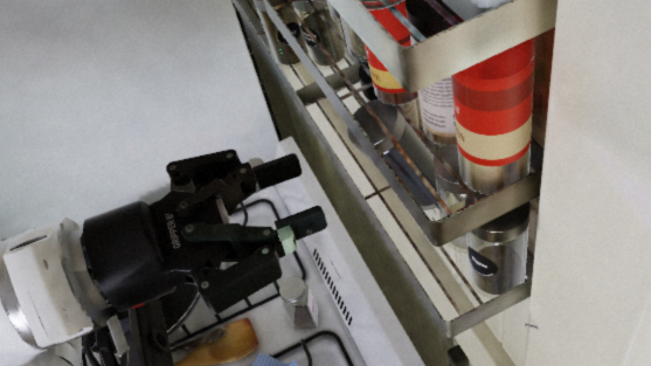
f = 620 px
Q1. What's the range from the camera to pixel column 244, row 183?
A1. ~500 mm.

Q2. I need the actual distance from pixel column 244, row 183 to the wooden utensil @ column 227, row 349, not the on-screen one.
A2. ~609 mm.

Q3. If I drew a straight line from pixel column 129, row 46 to pixel column 11, row 96, how long would it be?
A3. ~204 mm.

Q4. Find the depth of the wooden utensil @ column 227, row 349.
A4. ~1032 mm.

Q5. I need the actual distance from pixel column 381, row 313 to pixel column 63, row 132, not the on-screen one.
A5. ~636 mm.

